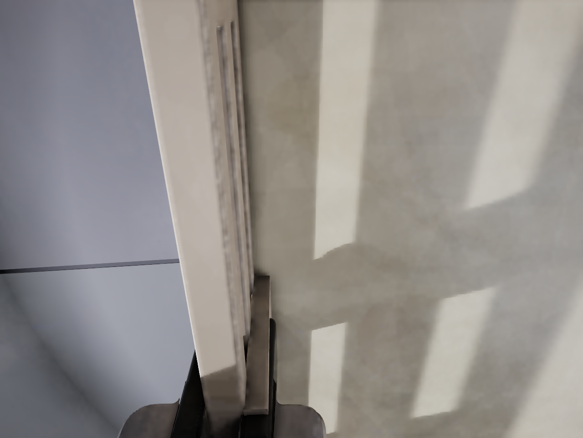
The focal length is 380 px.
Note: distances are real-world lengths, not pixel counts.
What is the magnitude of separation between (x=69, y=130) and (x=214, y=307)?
29.48 inches

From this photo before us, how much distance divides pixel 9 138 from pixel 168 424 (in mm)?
790

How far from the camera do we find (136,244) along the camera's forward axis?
0.80m

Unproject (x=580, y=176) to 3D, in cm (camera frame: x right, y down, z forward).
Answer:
(8.6, -1.3, 11.4)

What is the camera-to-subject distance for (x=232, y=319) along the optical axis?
7.2 centimetres

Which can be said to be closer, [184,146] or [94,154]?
[184,146]

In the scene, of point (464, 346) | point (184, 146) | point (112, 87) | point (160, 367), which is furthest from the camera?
point (160, 367)

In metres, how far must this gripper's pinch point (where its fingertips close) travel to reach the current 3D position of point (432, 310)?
0.07

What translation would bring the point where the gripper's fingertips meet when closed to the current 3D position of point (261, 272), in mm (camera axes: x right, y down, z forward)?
(5, -20, 7)

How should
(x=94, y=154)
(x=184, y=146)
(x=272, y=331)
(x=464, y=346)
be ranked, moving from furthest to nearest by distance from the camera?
1. (x=94, y=154)
2. (x=464, y=346)
3. (x=272, y=331)
4. (x=184, y=146)

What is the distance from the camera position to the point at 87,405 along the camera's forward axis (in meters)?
0.99

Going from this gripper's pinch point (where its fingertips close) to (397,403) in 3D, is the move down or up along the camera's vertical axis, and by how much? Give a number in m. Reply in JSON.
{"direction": "down", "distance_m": 0.041}

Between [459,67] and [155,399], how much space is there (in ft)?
3.65

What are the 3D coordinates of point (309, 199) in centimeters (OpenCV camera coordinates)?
(0.5, -0.6, 11.4)

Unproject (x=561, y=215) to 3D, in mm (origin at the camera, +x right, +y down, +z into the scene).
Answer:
(85, -1, 121)

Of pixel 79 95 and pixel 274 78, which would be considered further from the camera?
pixel 79 95

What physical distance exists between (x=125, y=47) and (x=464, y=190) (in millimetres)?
678

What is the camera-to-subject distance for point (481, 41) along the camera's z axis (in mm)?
94

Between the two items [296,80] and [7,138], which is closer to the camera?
[296,80]

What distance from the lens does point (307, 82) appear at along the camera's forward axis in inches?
3.84

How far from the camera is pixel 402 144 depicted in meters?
0.11

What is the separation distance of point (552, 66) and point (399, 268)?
70 mm

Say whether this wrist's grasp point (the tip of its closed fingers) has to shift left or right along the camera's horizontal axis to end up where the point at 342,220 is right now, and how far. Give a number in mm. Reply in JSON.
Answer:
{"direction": "right", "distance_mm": 31}

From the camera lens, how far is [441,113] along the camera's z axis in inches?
4.05

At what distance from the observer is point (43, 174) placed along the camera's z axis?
2.357ft

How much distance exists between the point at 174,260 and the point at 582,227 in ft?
2.59

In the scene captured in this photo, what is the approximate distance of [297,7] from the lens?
0.09 metres
